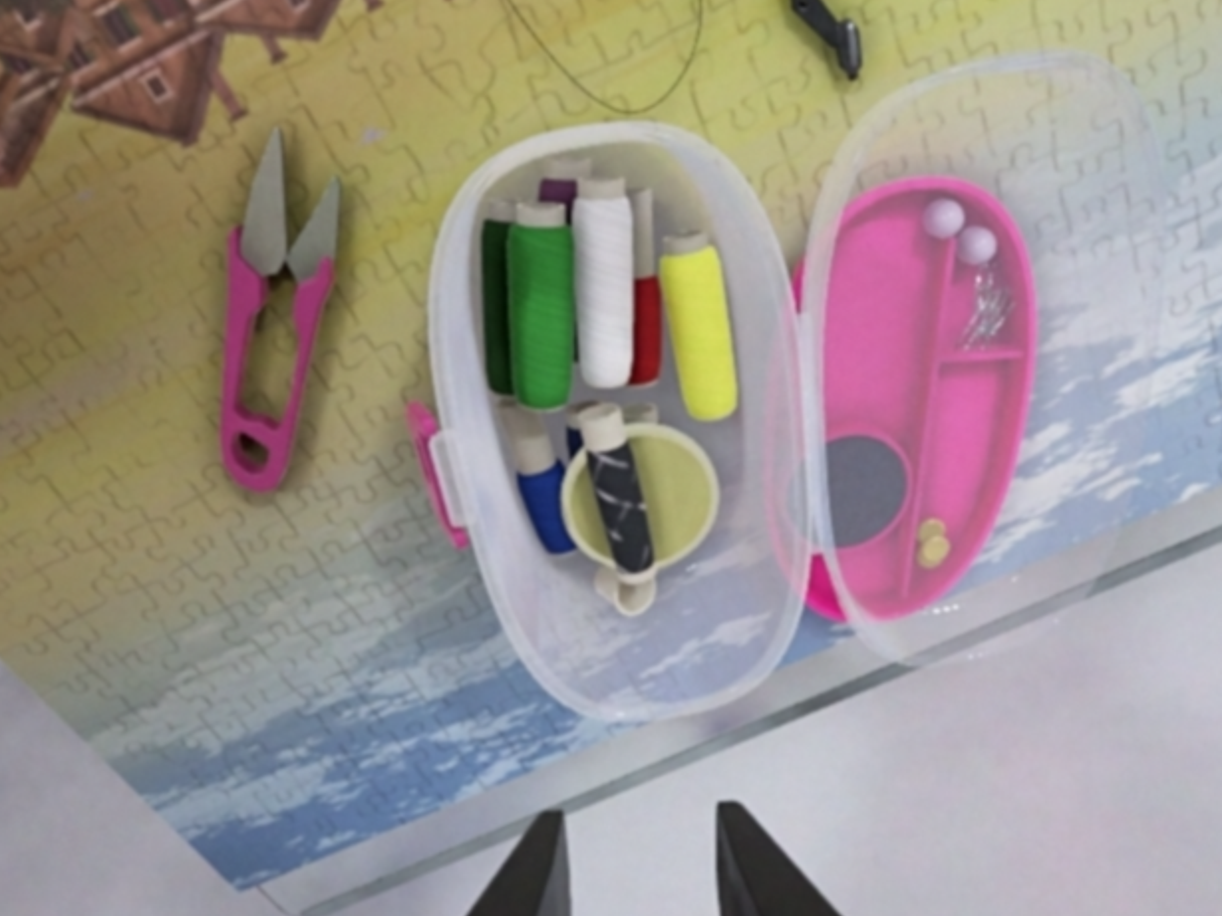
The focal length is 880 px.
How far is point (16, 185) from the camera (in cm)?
22.4
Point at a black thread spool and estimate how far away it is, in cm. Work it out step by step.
Pixel: (605, 434)
Edge pixels: (596, 405), (640, 581)
Apparent span = √((640 - 596)² + (581 - 405)²) = 181 px
Physical span ≈ 5.3 cm
Distance from the camera = focal length · physical span / apparent span = 880 · 5.3 / 181 = 25.8 cm
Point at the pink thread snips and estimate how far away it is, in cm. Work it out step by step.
Pixel: (261, 229)
Edge pixels: (228, 307), (321, 313)
Apparent span = √((321 - 228)² + (313 - 307)²) = 93 px
Physical span ≈ 2.4 cm
Distance from the camera = focal length · physical span / apparent span = 880 · 2.4 / 93 = 22.7 cm
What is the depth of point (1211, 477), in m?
0.300
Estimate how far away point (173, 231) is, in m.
0.232
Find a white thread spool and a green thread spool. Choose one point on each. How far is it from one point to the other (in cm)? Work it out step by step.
White thread spool: pixel (607, 330), depth ≈ 22.7 cm
Green thread spool: pixel (551, 247), depth ≈ 21.4 cm
Difference in the image plane ≈ 2.1 cm
Depth difference = 22.7 - 21.4 = 1.3 cm
Distance = √(difference in the image plane² + depth difference²) = √(2.1² + 1.3²) = 2.5 cm
